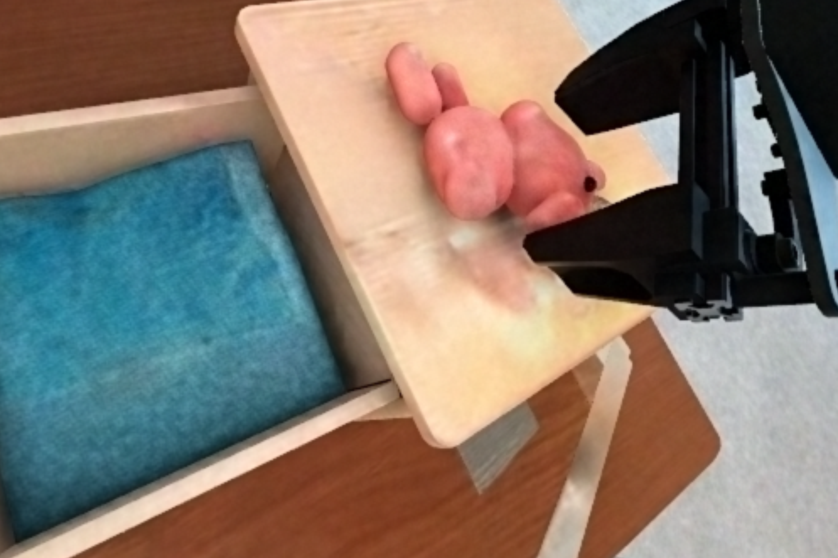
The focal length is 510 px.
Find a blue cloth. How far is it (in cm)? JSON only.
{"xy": [71, 317], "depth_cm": 16.2}
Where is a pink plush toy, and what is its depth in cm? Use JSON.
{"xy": [523, 164], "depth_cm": 16.4}
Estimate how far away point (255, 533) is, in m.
0.208
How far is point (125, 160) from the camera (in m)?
0.185
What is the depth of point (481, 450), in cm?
25.5
